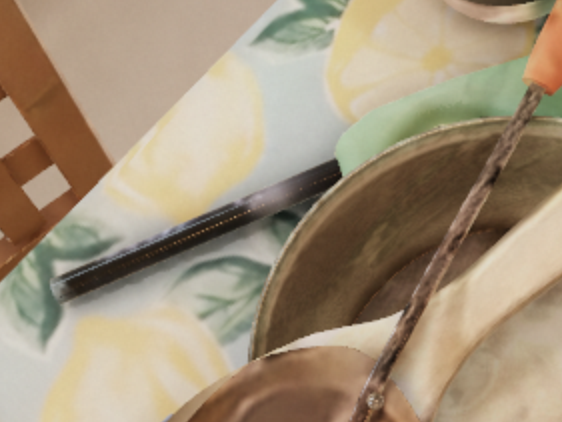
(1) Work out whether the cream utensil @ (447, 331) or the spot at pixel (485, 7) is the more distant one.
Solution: spot at pixel (485, 7)
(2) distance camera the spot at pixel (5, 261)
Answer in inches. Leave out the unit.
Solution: 32.0
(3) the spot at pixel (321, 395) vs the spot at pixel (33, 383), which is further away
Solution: spot at pixel (33, 383)
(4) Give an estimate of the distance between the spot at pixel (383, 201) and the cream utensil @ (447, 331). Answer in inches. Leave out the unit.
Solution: 2.5
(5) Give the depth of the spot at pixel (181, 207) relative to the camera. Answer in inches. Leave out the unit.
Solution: 20.7
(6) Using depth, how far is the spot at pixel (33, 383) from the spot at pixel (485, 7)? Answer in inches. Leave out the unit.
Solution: 8.3
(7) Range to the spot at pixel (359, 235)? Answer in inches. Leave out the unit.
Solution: 18.6
